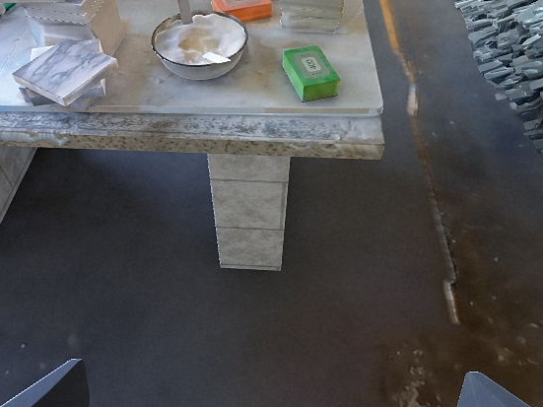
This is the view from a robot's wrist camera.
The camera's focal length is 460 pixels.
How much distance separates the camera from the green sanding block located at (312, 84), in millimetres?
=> The camera sees the green sanding block located at (312, 84) at a depth of 675 millimetres.
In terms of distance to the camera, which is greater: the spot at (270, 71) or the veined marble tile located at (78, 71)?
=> Depth comparison of the spot at (270, 71) and the veined marble tile located at (78, 71): the farther is the spot at (270, 71).
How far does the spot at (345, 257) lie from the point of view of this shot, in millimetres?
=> The spot at (345, 257) has a depth from the camera of 1492 millimetres.
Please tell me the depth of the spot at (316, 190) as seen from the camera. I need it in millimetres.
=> The spot at (316, 190) has a depth from the camera of 1660 millimetres.
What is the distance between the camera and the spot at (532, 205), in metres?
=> Relative to the camera, the spot at (532, 205) sits at a depth of 1.64 metres.
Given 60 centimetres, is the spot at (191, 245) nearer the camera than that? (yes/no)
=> no
